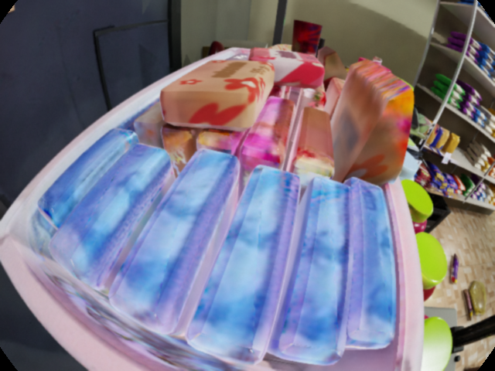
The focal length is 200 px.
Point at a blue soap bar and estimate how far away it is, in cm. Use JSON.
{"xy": [241, 337], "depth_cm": 4.3}
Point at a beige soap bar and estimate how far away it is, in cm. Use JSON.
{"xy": [204, 93], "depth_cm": 8.8}
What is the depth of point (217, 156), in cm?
9.1
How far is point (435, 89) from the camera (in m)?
0.71
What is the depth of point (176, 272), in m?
0.05
